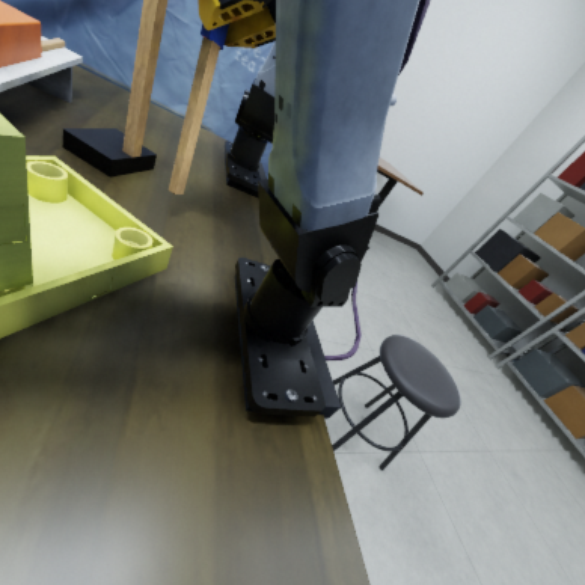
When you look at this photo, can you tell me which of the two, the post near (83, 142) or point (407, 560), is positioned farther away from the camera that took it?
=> point (407, 560)
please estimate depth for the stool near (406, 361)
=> roughly 95.7cm
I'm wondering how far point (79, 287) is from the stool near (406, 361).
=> roughly 94.4cm
